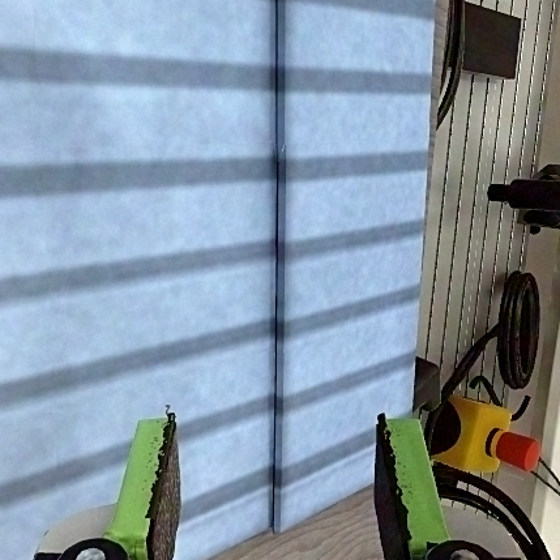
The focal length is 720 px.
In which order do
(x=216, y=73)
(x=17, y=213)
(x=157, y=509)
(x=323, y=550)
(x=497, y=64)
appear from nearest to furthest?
(x=157, y=509), (x=17, y=213), (x=216, y=73), (x=323, y=550), (x=497, y=64)

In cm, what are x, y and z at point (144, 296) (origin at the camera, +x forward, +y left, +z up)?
(19.9, 3.8, -0.5)

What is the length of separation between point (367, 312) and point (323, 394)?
0.114 feet

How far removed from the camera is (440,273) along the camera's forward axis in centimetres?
74.9

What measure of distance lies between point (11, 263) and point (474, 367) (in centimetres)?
73.1

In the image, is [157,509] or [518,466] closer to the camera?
[157,509]

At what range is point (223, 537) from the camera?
0.779ft

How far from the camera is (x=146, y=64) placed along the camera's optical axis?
187 millimetres

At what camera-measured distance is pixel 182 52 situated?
19.4 cm

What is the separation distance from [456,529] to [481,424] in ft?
2.156

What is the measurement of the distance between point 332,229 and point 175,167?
0.215ft

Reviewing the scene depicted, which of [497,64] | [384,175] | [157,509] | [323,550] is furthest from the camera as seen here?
[497,64]

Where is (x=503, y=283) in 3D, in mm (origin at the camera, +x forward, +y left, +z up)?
(847, -262, -5)

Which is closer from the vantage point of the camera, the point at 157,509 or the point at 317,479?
the point at 157,509

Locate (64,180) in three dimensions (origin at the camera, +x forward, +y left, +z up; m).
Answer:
(0.176, 0.053, 0.024)

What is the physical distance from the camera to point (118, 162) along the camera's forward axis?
186 mm

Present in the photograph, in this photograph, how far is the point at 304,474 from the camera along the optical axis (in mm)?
255

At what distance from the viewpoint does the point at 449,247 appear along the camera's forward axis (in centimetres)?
75.2

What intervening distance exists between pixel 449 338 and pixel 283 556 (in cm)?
54.8

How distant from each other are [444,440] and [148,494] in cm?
67.9

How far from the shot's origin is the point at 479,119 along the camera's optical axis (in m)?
0.751

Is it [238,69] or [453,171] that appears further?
[453,171]

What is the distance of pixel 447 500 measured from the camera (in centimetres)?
84.2
